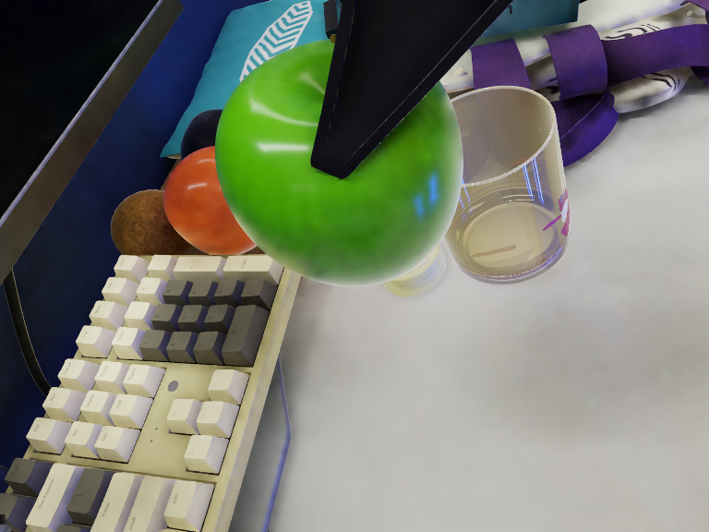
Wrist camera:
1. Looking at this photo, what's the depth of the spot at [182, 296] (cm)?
about 37.9 centimetres
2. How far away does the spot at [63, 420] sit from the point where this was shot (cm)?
about 35.3 centimetres
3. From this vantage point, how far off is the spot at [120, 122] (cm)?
about 50.6 centimetres
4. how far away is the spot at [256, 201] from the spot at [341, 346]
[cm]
about 23.1 centimetres
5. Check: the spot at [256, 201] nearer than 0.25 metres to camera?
yep
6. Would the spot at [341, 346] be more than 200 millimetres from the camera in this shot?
yep
